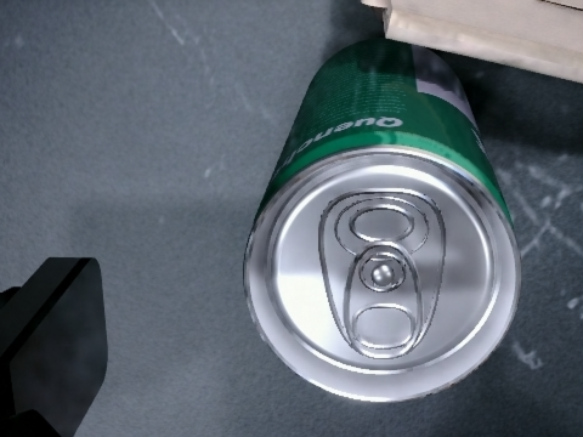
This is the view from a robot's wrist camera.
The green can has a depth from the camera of 17.2 cm.
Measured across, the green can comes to 5.0 cm.
